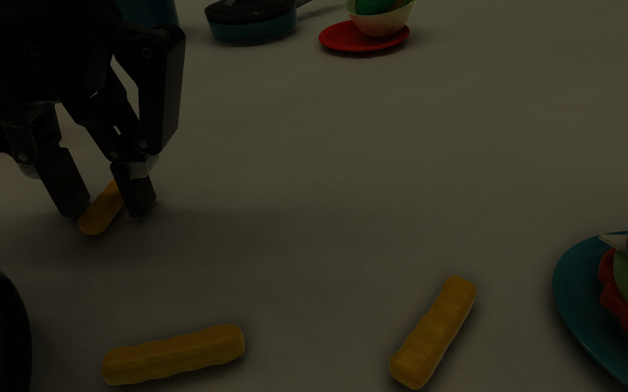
Is the gap between the camera and the cream bowl seen at (x=390, y=21) smaller than 0.2 m? Write 1 for yes and 0 for no.
0

Need to know the nearer one: the surface at (x=394, y=91) or the yellow fry seen at (x=103, y=207).
yellow fry seen at (x=103, y=207)

Depth comparison between the surface at (x=111, y=225) and the surface at (x=172, y=378): which is farther?
surface at (x=111, y=225)

